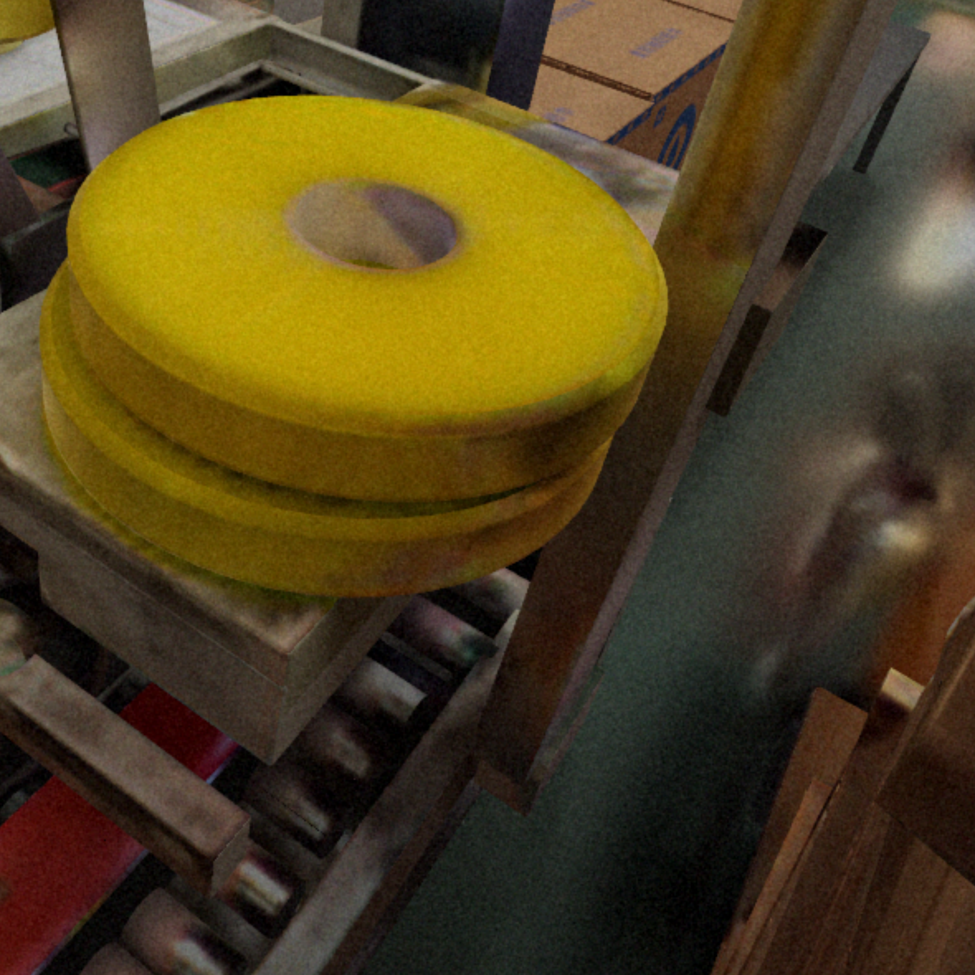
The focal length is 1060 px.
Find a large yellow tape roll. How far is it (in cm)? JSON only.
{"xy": [177, 285], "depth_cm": 45.7}
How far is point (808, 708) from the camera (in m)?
1.445
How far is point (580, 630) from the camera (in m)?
0.814
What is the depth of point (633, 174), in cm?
81.5
